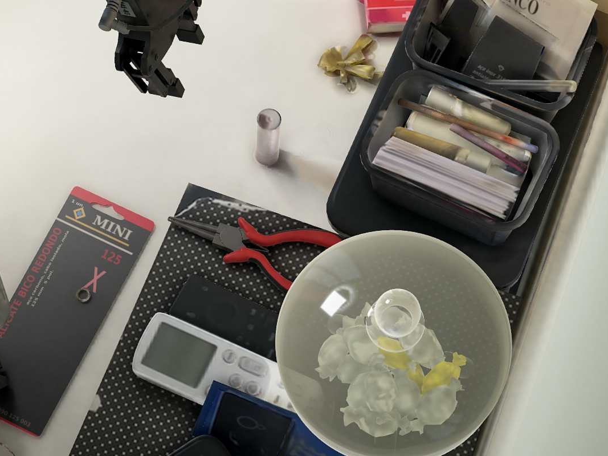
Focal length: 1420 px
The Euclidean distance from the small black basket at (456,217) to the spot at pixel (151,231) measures 26.3 centimeters.
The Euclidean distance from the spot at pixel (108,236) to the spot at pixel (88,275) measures 3.5 centimeters.
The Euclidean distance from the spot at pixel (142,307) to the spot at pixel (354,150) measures 19.8 centimeters.
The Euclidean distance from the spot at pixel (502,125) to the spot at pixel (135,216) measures 31.1 centimeters.
